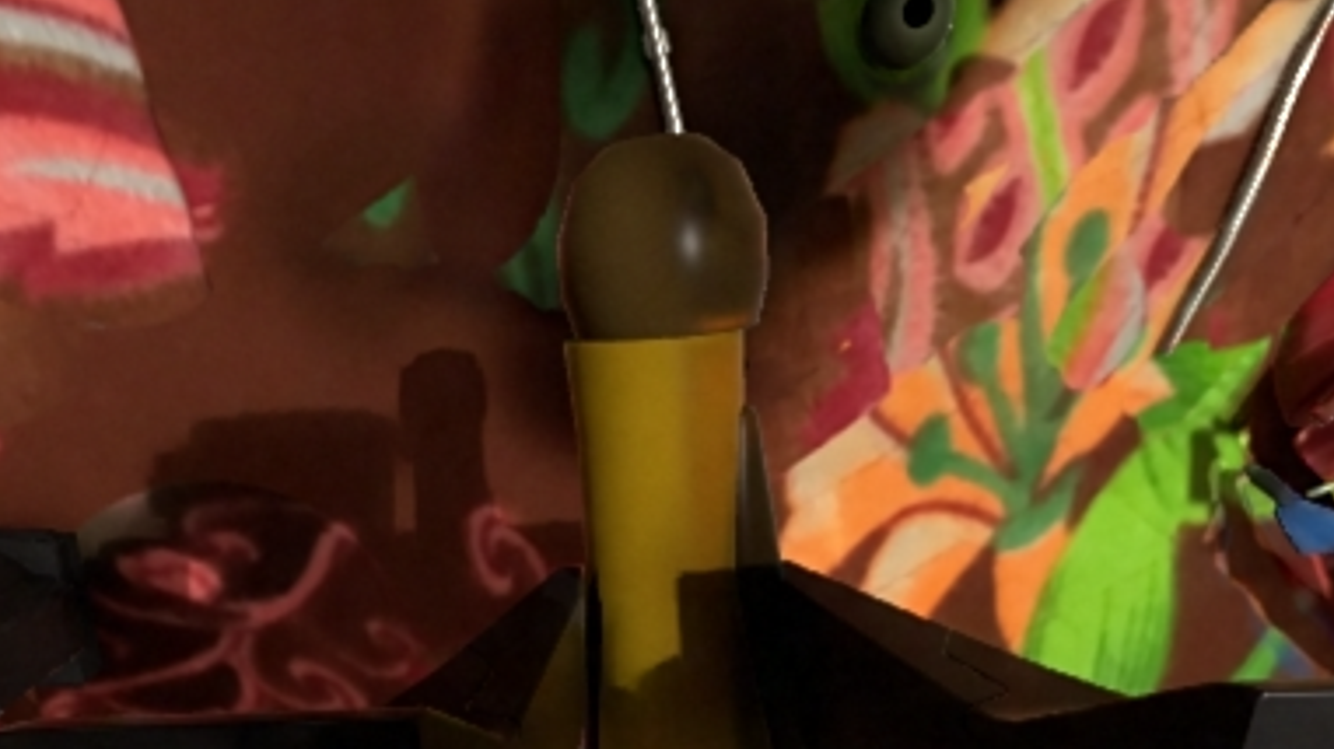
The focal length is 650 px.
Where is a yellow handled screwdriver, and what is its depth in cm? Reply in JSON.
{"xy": [709, 722], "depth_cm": 9.1}
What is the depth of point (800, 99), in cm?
19.9
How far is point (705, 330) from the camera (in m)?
0.080
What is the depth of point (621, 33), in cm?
19.5
